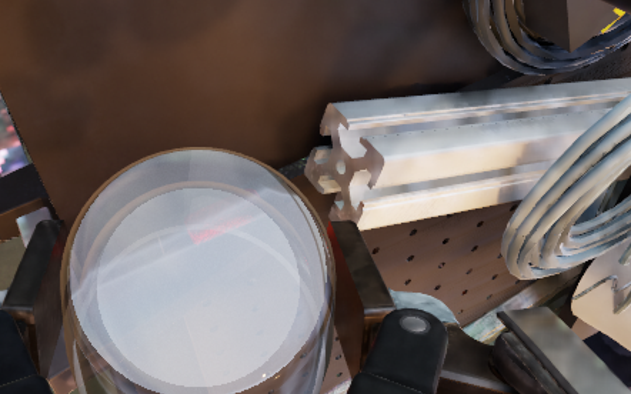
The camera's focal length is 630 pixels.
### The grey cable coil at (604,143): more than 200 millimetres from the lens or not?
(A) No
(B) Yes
B

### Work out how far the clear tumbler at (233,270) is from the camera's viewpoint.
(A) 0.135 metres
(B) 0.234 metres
A

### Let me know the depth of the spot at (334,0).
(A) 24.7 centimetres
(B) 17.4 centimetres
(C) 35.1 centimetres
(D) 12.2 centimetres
A

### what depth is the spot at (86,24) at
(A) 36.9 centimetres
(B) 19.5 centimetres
B

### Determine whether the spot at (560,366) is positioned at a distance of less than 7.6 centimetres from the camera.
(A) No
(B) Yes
A

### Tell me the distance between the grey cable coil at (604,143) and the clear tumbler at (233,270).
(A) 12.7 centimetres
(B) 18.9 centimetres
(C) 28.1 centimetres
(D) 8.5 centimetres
B

